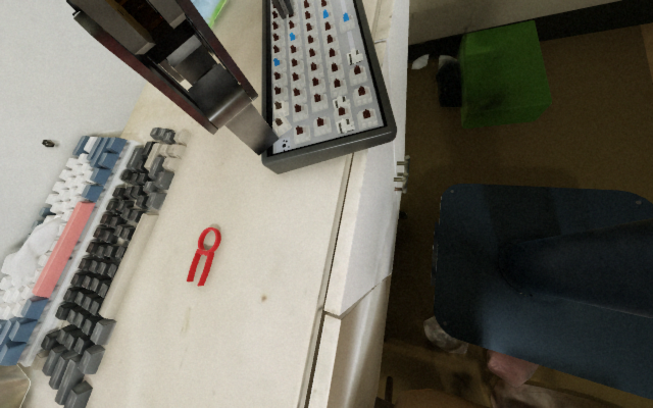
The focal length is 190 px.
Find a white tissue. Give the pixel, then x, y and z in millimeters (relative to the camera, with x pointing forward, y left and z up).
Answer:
(31, 253), at (243, 370, -62)

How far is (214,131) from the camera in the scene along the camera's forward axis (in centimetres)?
10.4

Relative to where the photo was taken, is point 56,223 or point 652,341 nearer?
point 56,223

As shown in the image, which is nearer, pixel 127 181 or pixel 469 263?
pixel 127 181

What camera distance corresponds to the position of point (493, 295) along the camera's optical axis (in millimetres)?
610

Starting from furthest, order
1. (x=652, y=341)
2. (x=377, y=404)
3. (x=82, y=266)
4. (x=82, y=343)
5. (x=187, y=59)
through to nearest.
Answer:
1. (x=652, y=341)
2. (x=377, y=404)
3. (x=82, y=266)
4. (x=82, y=343)
5. (x=187, y=59)

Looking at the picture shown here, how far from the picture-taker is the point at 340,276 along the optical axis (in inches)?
5.65

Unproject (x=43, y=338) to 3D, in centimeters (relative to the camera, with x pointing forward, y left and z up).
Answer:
(22.9, 33.5, -15.9)

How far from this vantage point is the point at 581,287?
368mm

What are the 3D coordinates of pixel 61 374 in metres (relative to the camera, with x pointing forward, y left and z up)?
(0.206, 0.281, -0.181)

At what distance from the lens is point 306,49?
19.8 cm

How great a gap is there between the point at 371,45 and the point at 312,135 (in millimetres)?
97

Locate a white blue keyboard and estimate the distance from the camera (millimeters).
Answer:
(85, 209), 251 millimeters

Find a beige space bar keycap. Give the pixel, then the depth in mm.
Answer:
(144, 228), 227 mm

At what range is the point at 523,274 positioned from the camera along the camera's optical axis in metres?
0.529

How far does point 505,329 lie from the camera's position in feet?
1.900

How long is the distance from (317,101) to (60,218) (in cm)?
37.2

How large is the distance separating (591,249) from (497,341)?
410 millimetres

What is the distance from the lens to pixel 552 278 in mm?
430

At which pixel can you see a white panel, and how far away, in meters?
(350, 287), 0.158 meters

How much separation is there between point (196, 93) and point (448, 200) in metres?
0.820
